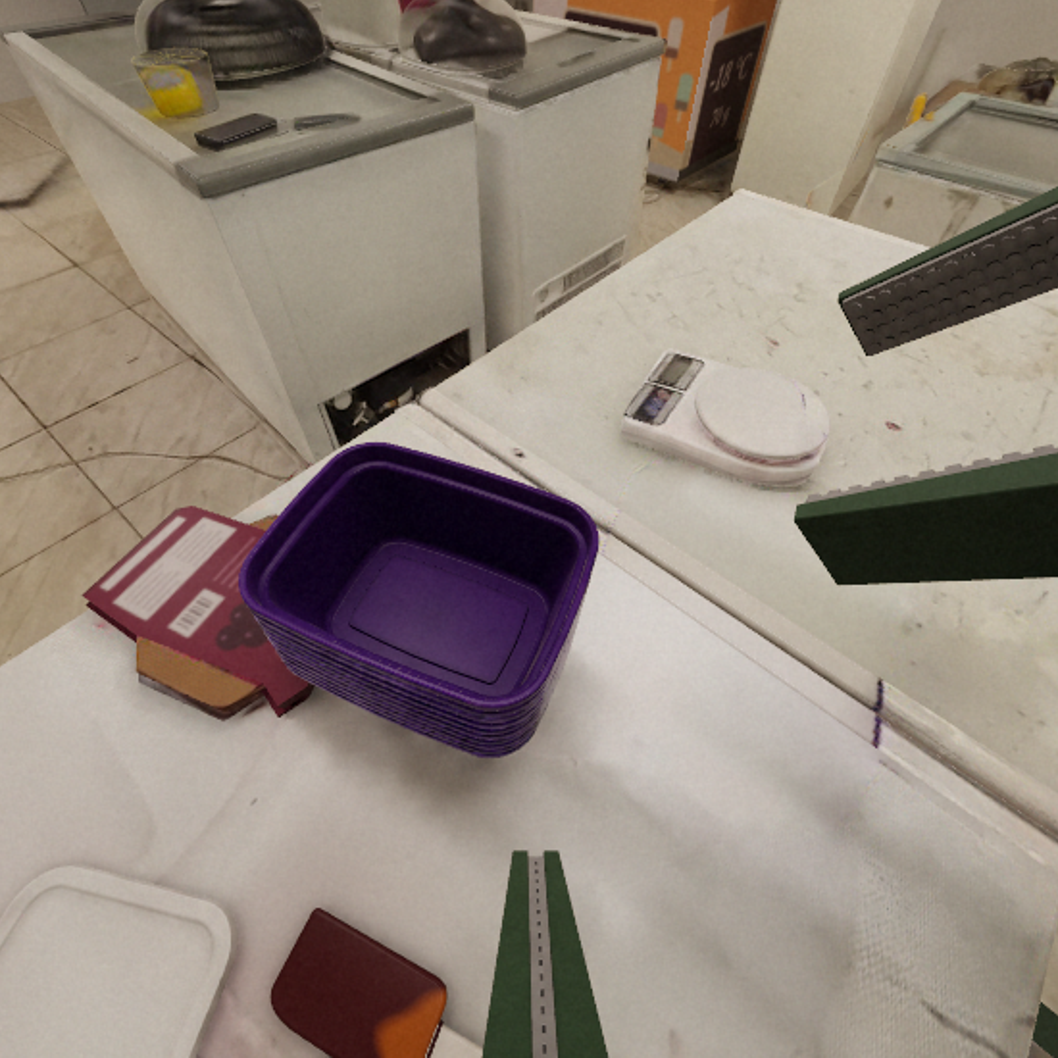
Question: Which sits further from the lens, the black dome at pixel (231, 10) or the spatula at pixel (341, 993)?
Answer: The black dome

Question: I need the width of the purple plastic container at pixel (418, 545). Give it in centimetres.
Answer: About 16.9 centimetres

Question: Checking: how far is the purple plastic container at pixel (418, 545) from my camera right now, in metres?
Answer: About 0.368 metres

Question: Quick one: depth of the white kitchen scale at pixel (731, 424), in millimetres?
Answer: About 497 millimetres

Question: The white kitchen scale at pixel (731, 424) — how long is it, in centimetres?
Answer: About 17.6 centimetres

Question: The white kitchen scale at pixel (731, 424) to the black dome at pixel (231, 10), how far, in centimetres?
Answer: About 146.9 centimetres

